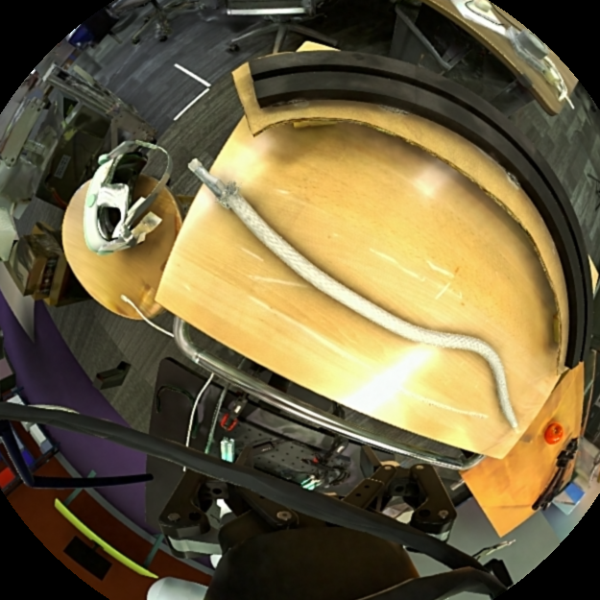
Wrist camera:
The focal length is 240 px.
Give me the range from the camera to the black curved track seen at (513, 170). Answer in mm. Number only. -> 174
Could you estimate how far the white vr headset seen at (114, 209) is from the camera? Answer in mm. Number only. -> 347
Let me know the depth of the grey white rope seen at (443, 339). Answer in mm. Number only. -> 259
